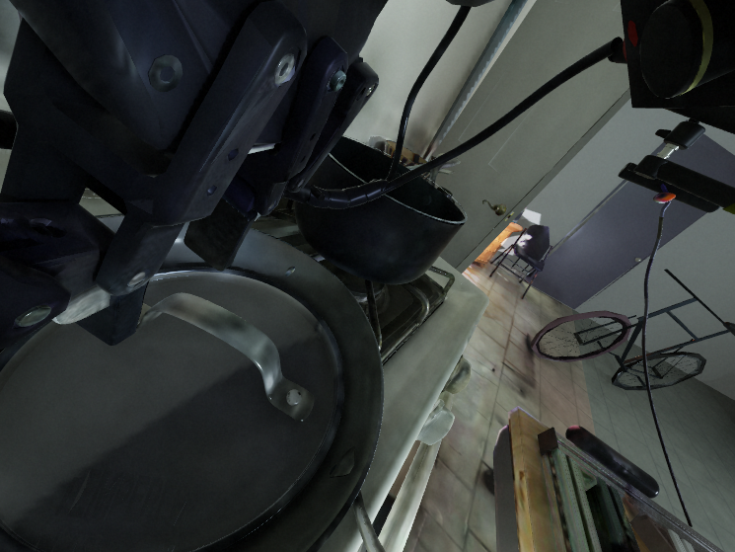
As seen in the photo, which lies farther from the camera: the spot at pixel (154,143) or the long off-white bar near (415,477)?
long off-white bar near (415,477)

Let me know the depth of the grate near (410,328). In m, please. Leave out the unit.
0.281

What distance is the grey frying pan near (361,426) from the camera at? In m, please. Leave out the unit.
0.151

